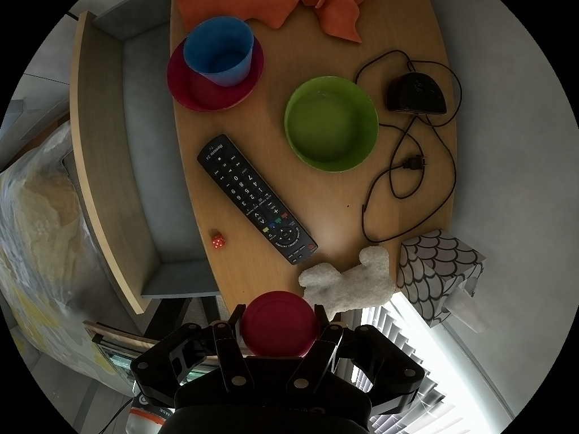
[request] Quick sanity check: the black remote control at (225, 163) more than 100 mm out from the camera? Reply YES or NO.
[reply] YES
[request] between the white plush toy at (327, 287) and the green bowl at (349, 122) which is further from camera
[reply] It would be the white plush toy.
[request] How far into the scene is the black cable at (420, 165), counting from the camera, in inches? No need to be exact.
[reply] I'd say 11 in.
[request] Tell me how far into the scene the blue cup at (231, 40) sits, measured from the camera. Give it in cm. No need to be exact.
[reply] It's 19 cm away.
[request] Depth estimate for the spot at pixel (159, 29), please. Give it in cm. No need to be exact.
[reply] I'd estimate 33 cm.
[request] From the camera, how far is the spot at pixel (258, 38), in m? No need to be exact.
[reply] Approximately 0.21 m.
